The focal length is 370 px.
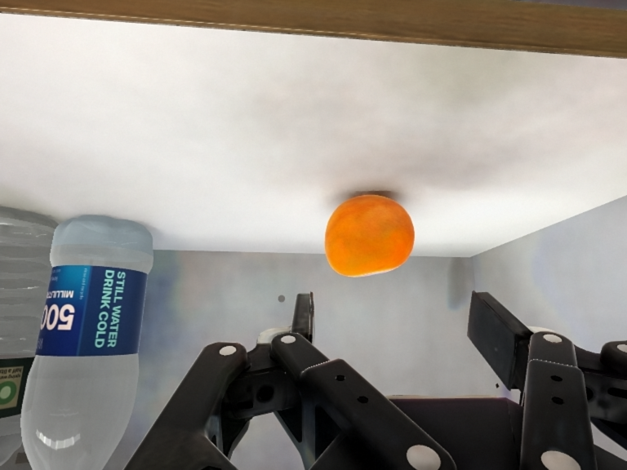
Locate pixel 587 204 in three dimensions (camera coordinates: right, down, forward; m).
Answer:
(0.184, -0.021, 0.251)

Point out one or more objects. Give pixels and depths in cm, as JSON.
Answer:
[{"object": "orange toy fruit", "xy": [358, 234], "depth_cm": 20.6}, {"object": "plastic water bottle", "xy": [80, 354], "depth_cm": 25.2}]

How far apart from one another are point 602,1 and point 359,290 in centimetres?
58.8

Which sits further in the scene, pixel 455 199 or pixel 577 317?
pixel 577 317

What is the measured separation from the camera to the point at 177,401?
0.090 m

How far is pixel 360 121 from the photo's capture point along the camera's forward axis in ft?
0.509

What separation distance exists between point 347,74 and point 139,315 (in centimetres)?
24.8

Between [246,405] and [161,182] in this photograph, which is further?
[161,182]

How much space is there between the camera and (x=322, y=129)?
0.161 meters

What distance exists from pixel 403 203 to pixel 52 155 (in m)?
0.203

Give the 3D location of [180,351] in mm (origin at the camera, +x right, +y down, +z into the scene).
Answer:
(-134, 117, 377)

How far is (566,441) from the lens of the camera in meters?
0.073

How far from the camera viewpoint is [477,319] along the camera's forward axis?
0.508ft

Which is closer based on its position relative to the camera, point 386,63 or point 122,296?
point 386,63

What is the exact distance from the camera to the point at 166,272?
395 millimetres

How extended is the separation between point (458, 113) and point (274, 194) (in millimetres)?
123

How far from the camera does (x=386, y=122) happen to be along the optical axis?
0.511ft

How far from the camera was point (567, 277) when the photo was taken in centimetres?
28.3
